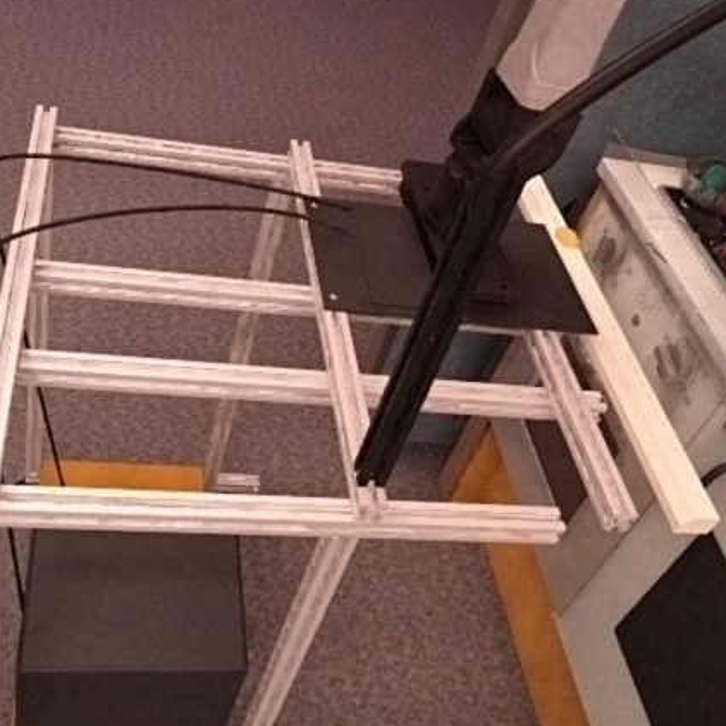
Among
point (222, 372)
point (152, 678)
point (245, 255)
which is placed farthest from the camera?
point (245, 255)

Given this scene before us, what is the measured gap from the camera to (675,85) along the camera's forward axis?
1125 mm

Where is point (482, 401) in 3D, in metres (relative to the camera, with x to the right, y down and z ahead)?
(0.098, 0.032, 0.754)

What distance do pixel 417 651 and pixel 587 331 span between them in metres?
0.65

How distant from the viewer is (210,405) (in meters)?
1.50

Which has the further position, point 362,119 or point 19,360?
point 362,119

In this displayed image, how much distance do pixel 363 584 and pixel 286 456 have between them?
249mm

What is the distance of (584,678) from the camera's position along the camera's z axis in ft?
3.51

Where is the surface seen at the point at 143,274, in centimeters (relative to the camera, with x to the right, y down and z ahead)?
(-18.6, -7.5, 74.9)

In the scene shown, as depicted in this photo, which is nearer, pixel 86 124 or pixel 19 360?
pixel 19 360

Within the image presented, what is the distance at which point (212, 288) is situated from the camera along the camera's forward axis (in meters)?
0.76

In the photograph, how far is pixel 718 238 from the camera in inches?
39.69

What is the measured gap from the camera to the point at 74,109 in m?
2.02

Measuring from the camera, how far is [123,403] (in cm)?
145.0

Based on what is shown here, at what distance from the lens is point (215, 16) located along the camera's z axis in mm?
2548

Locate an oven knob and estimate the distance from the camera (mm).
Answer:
(676, 355), 923 mm

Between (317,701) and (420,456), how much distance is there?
0.48 meters

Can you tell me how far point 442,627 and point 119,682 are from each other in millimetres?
628
